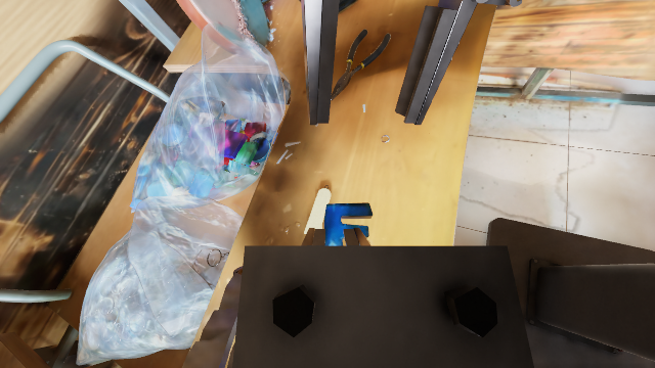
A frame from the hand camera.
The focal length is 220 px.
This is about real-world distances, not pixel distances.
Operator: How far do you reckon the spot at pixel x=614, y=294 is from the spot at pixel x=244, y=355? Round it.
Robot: About 74cm
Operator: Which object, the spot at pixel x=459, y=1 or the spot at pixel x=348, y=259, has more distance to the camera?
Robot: The spot at pixel x=459, y=1
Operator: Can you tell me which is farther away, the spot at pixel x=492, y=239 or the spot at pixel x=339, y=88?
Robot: The spot at pixel x=492, y=239
